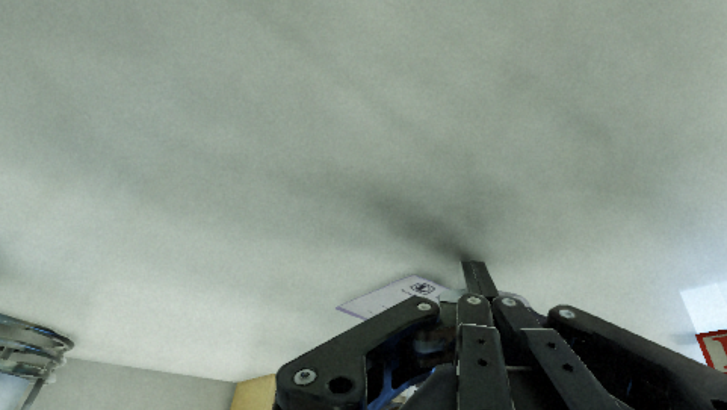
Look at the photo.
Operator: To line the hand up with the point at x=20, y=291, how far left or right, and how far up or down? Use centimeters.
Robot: 28.1 left / 3.0 down
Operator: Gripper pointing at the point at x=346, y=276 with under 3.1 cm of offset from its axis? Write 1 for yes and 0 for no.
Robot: 0
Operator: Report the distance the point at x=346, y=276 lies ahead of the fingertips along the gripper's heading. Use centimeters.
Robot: 1.1
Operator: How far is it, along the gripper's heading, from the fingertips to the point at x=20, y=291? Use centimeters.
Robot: 3.6
